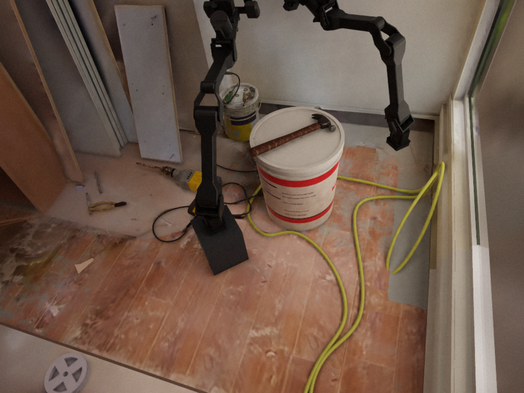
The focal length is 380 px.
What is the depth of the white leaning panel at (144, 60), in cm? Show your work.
True span ≈ 65.6 cm
Endpoints: (138, 5), (157, 160)
Apparent span = √((157 − 138)² + (160 − 5)²) = 156 px
Depth = focal length × true span ÷ apparent span = 380 × 65.6 ÷ 156 = 159.8 cm
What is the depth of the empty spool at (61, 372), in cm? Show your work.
True span ≈ 12.9 cm
Endpoints: (46, 372), (88, 372)
Apparent span = 88 − 46 = 42 px
Depth = focal length × true span ÷ apparent span = 380 × 12.9 ÷ 42 = 116.7 cm
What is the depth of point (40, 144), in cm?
160.1
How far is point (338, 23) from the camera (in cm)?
130.3
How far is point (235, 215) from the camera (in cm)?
153.2
